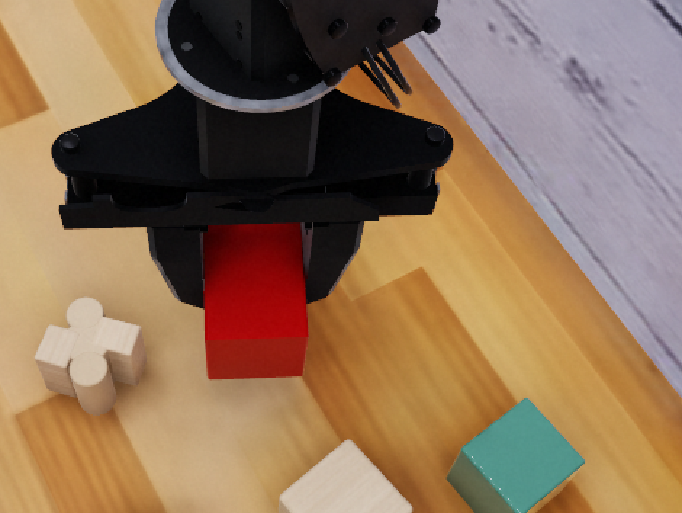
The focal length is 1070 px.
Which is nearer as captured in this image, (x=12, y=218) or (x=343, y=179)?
(x=343, y=179)

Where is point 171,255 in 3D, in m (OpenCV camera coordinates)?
(-0.046, 0.000, 0.291)

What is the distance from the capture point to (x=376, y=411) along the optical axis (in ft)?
1.196

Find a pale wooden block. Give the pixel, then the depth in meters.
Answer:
(74,359), 0.336 meters

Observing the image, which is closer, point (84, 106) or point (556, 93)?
point (556, 93)

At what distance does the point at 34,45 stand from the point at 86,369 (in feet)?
0.527

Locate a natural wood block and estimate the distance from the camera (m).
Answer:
(353,507), 0.318 m

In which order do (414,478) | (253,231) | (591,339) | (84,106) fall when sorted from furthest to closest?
1. (84,106)
2. (591,339)
3. (414,478)
4. (253,231)

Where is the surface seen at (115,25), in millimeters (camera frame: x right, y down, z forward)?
(-93, -95, 439)

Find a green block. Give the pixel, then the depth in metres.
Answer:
(539,455), 0.330 metres

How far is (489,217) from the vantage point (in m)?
0.407

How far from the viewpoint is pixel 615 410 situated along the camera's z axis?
372 mm

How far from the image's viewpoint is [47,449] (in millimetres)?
348

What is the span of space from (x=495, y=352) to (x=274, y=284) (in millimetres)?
103

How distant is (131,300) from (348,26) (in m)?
0.188

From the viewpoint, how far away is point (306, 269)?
0.310 meters

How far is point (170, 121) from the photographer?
27.6 cm

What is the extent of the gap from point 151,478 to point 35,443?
0.040 m

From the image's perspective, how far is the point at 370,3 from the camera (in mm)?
216

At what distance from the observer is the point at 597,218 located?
37.5cm
